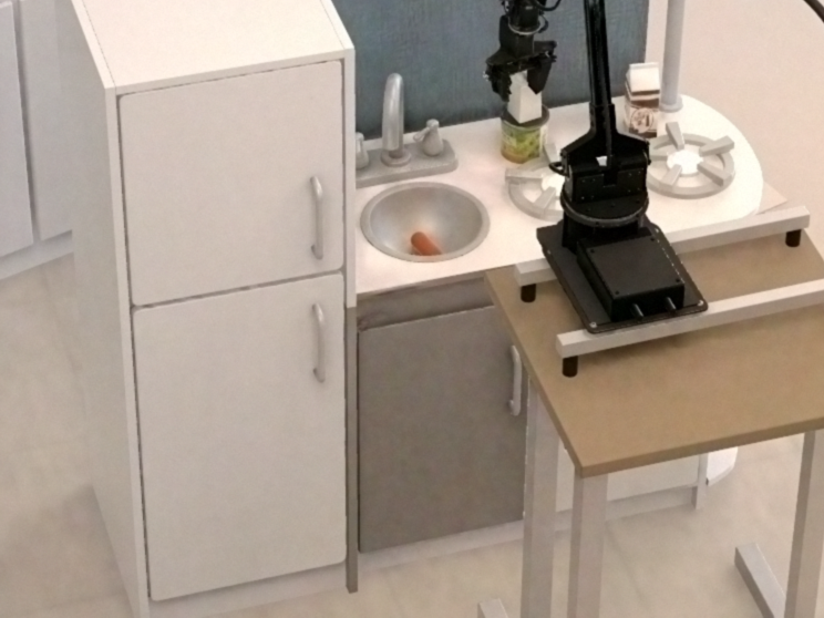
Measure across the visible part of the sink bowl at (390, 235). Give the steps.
Actual size ≈ 16.4 cm
Opposite edges: (360, 222), (490, 222)
Size in pixels = 490 − 360 = 130 px
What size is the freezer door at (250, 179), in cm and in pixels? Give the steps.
Actual size ≈ 25.9 cm
Opposite edges: (124, 200), (341, 165)
Size in pixels = √((341 − 124)² + (200 − 165)²) = 220 px
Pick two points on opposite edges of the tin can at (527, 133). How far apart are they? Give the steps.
Actual size ≈ 6.0 cm
Opposite edges: (500, 133), (546, 133)
Size in pixels = 546 − 500 = 46 px
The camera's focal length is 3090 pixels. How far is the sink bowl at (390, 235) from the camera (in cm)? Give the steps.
Distance = focal length × actual size ÷ size in pixels = 3090 × 16.4 ÷ 130 = 389.8 cm
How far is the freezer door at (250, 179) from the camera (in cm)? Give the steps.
Distance = focal length × actual size ÷ size in pixels = 3090 × 25.9 ÷ 220 = 363.8 cm
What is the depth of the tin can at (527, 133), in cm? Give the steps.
Distance = focal length × actual size ÷ size in pixels = 3090 × 6.0 ÷ 46 = 403.0 cm
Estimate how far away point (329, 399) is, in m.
3.844
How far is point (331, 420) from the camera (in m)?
3.866
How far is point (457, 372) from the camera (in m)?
3.896
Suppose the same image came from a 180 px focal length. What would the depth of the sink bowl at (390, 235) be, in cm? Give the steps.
Distance = focal length × actual size ÷ size in pixels = 180 × 16.4 ÷ 130 = 22.7 cm
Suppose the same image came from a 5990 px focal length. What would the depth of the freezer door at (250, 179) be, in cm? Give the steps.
Distance = focal length × actual size ÷ size in pixels = 5990 × 25.9 ÷ 220 = 705.2 cm
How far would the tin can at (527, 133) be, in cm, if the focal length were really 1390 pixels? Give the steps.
Distance = focal length × actual size ÷ size in pixels = 1390 × 6.0 ÷ 46 = 181.3 cm
